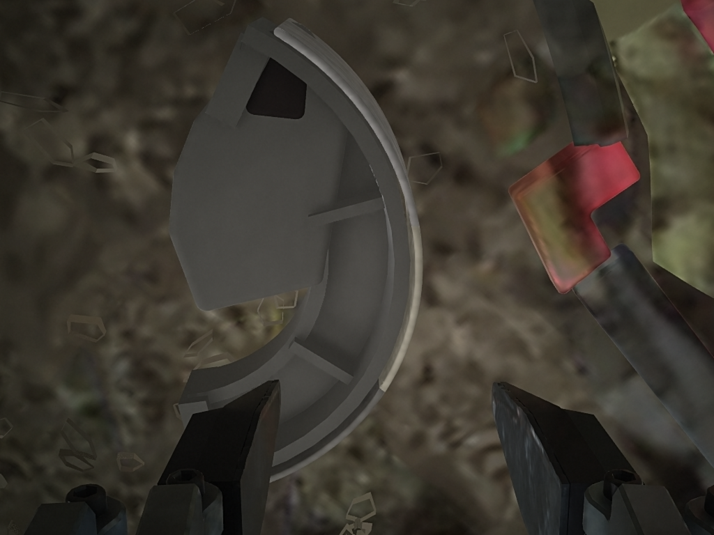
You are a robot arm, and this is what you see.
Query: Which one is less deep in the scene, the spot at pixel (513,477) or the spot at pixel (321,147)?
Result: spot at pixel (513,477)
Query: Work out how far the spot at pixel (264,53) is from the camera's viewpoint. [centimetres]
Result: 17.8
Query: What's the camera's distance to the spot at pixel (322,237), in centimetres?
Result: 20.1
